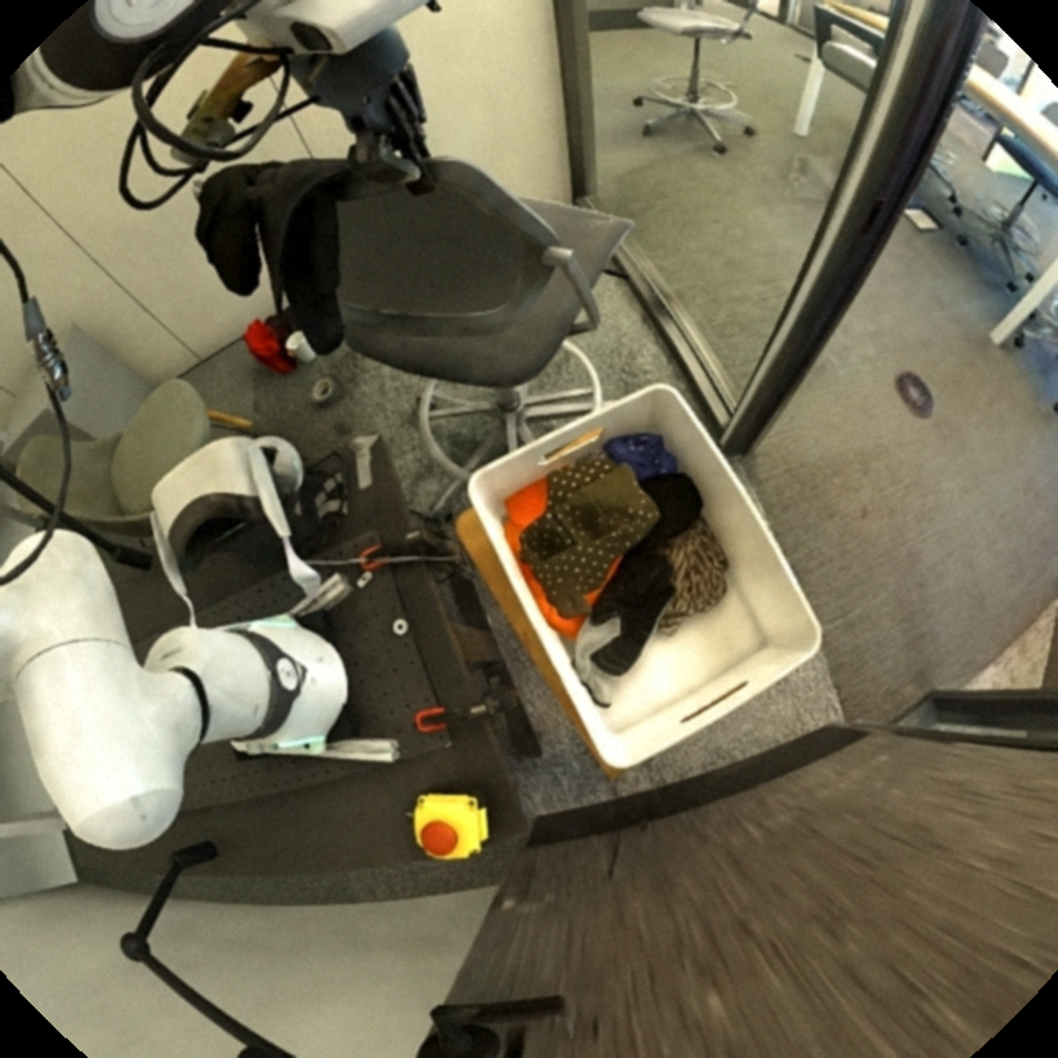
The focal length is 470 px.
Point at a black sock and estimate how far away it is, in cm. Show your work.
Pixel: (599, 640)
Edges: (585, 686), (660, 554)
Size in pixels = sqrt((660 - 585)**2 + (686 - 554)**2) = 152 px
True size ~ 20.2 cm
Distance from the camera = focal length * true size / size in pixels = 470 * 20.2 / 152 = 62.5 cm
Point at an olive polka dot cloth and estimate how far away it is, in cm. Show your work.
Pixel: (556, 539)
Edges: (537, 583), (654, 503)
Size in pixels = sqrt((654 - 537)**2 + (583 - 503)**2) = 142 px
True size ~ 17.6 cm
Distance from the camera = focal length * true size / size in pixels = 470 * 17.6 / 142 = 58.3 cm
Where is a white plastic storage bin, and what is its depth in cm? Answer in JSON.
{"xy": [642, 714], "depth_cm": 61.9}
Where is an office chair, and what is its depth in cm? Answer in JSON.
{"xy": [422, 291], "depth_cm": 55.2}
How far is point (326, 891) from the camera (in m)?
1.15
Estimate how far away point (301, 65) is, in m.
0.16
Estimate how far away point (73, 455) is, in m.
1.04
